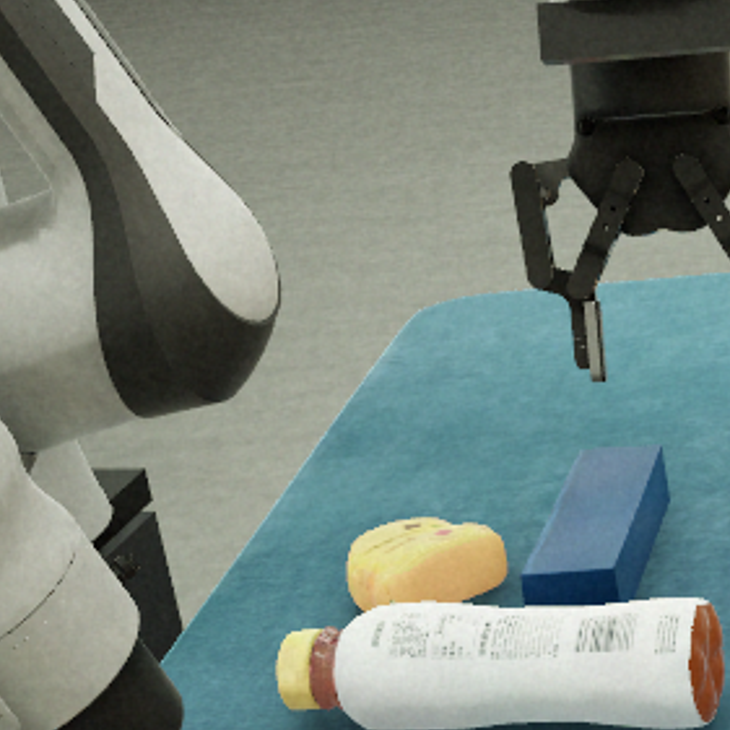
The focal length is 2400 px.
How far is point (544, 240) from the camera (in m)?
1.108
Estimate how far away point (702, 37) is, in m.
1.039
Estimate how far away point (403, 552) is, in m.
1.316
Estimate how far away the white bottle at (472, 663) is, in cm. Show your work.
Actual span ≈ 20.9 cm
Endpoints: (309, 663), (724, 663)
Apparent span = 724 − 309 = 415 px
Depth = focal length × actual span / apparent span = 2400 × 20.9 / 415 = 120.9 cm
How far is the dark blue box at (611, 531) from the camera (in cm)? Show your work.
Actual span ≈ 6.1 cm
Endpoints: (551, 510), (652, 547)
Apparent span = √((652 − 551)² + (547 − 510)²) = 108 px
Depth = focal length × actual span / apparent span = 2400 × 6.1 / 108 = 135.6 cm
